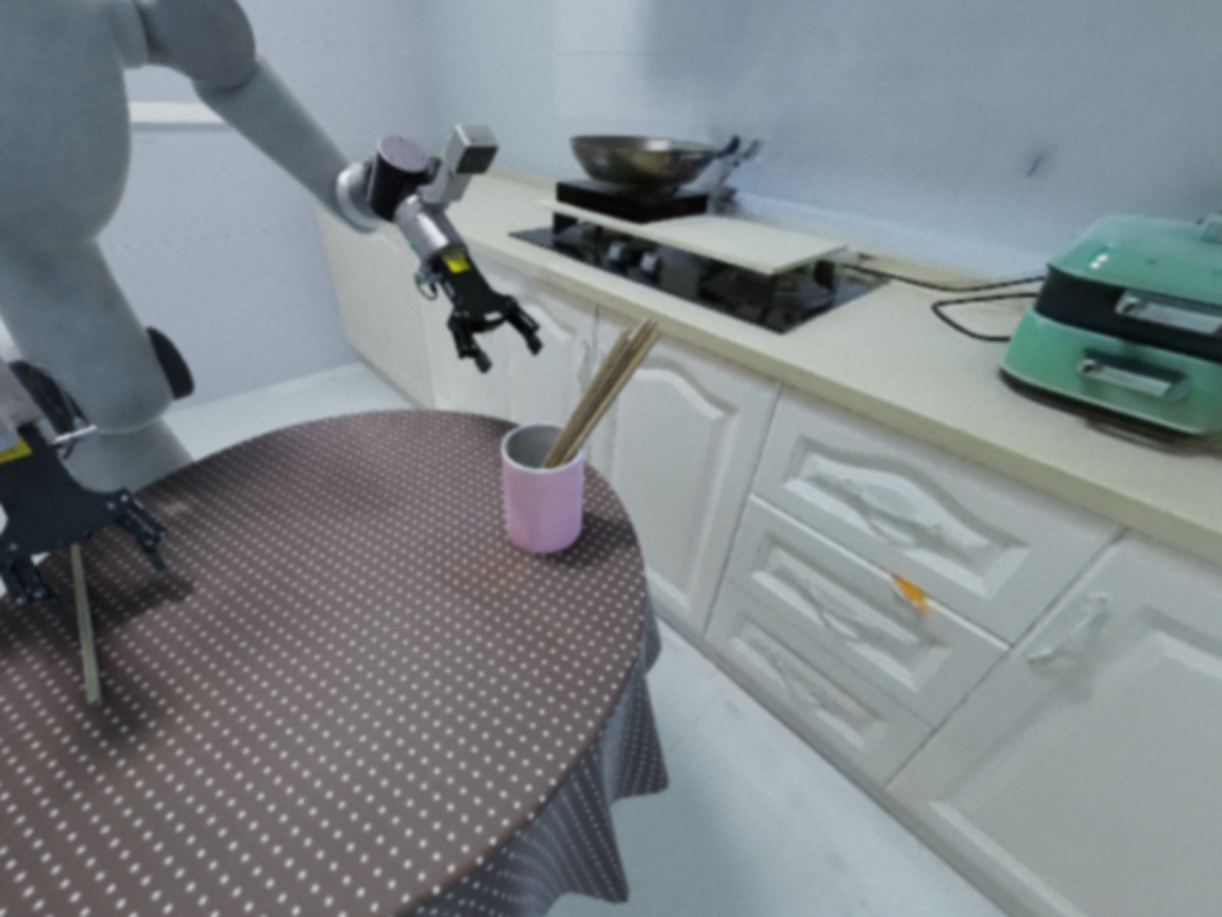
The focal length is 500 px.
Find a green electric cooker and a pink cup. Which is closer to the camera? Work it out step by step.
Green electric cooker: at (1174, 333), depth ≈ 56.1 cm
Pink cup: at (530, 493), depth ≈ 48.3 cm
Comparison: 48.3 < 56.1
Closer: pink cup
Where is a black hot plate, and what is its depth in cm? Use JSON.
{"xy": [660, 208], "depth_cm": 109.1}
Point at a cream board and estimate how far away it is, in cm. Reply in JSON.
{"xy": [775, 252], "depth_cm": 93.7}
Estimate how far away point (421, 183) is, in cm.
59.2
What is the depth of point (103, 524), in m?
0.416
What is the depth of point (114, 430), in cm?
65.2
